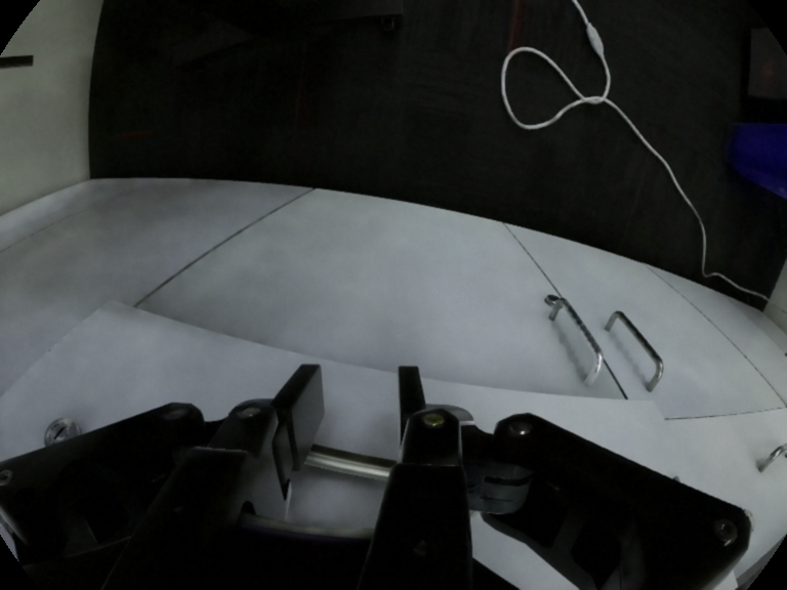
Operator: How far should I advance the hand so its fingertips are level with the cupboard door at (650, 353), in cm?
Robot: 11.0 cm
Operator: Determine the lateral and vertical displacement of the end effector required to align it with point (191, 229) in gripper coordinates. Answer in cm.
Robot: 26.7 cm left, then 9.0 cm up
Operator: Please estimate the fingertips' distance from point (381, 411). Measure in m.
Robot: 0.044 m
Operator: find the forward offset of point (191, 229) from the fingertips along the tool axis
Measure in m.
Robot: 0.272 m
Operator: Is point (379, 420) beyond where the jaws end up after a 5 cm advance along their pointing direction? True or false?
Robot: false
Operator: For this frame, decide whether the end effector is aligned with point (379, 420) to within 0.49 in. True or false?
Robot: false
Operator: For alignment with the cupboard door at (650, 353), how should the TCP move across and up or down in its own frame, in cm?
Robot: 25.2 cm right, then 3.5 cm down
